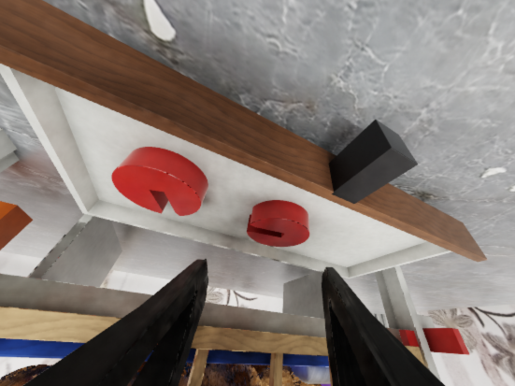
The camera's distance to the weight at (291, 222) comes out to 11.2 centimeters.
To fit around the weight at (291, 222), the fingers should spread 4.0 centimeters.
